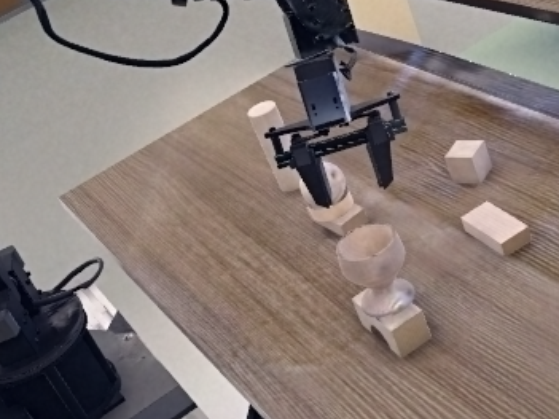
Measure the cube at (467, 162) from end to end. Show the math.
Real span ≈ 4.4 cm
Edge pixels: (446, 162), (491, 162)
Span in the image = 491 - 446 = 45 px
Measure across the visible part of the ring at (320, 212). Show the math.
Real span ≈ 4.0 cm
Edge pixels: (312, 215), (351, 198)
Span in the image = sqrt((351 - 312)^2 + (215 - 198)^2) = 43 px
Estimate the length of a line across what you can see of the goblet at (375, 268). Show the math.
Real span ≈ 7.3 cm
Edge pixels: (361, 225), (391, 315)
Span in the image = sqrt((391 - 361)^2 + (315 - 225)^2) = 95 px
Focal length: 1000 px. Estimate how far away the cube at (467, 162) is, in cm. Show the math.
Distance from the camera = focal length * real span / span in the image = 1000 * 4.4 / 45 = 97.8 cm
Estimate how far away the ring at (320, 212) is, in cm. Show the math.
Distance from the camera = focal length * real span / span in the image = 1000 * 4.0 / 43 = 93.0 cm
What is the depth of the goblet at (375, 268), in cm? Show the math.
Distance from the camera = focal length * real span / span in the image = 1000 * 7.3 / 95 = 76.8 cm
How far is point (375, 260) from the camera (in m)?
0.730
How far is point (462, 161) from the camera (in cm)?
92.3
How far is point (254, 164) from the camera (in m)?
1.103
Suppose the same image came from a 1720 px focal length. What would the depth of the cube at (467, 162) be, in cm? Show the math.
Distance from the camera = focal length * real span / span in the image = 1720 * 4.4 / 45 = 168.2 cm
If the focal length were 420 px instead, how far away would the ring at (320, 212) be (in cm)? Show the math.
Distance from the camera = focal length * real span / span in the image = 420 * 4.0 / 43 = 39.1 cm
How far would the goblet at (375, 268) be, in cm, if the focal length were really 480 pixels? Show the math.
Distance from the camera = focal length * real span / span in the image = 480 * 7.3 / 95 = 36.9 cm
